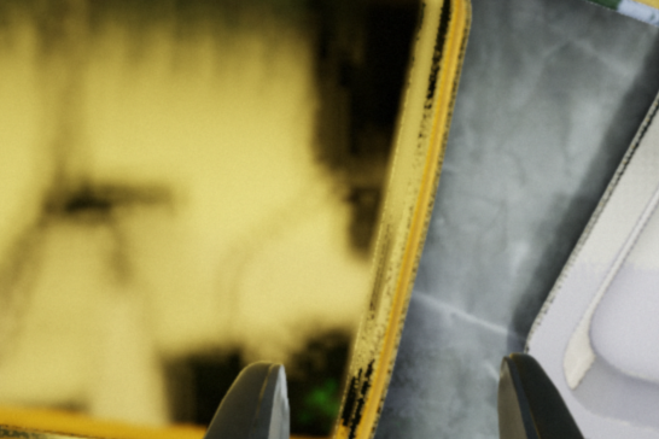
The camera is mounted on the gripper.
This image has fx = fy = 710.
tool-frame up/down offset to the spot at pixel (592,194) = Up by 0.8 cm
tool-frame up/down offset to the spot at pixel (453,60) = Up by 4.6 cm
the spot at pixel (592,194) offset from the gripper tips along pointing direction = 7.6 cm
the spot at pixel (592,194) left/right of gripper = Right
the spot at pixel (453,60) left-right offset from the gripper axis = Right by 1.2 cm
